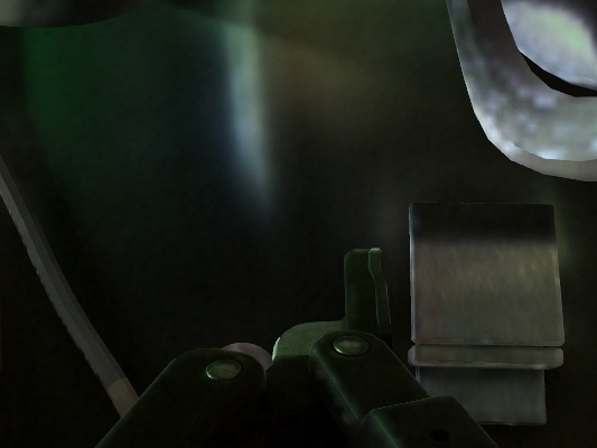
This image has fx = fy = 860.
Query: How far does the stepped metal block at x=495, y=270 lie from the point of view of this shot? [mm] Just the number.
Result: 186
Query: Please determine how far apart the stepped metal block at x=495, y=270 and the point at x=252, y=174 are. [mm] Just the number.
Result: 62
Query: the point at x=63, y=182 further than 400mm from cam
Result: No
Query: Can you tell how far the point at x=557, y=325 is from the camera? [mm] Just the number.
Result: 182
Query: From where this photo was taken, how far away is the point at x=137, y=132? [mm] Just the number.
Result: 211
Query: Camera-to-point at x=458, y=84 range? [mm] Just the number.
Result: 212
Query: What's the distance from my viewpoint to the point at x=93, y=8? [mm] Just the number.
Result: 101
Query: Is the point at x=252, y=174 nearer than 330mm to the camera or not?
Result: Yes
